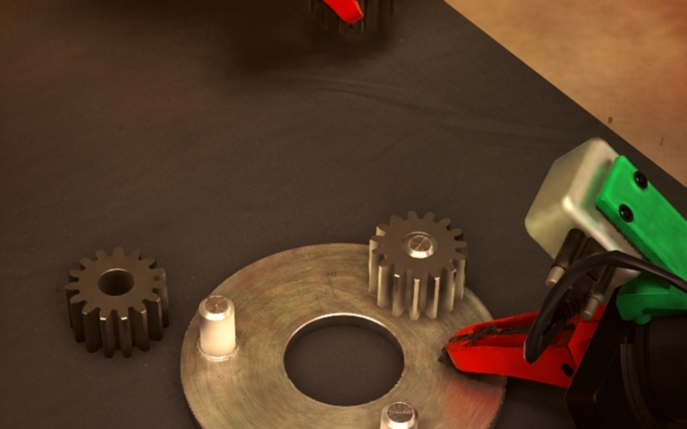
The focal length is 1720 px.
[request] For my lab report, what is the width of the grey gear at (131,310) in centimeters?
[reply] ~4.2 centimetres
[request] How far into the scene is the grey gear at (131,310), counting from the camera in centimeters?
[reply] ~71.9 centimetres
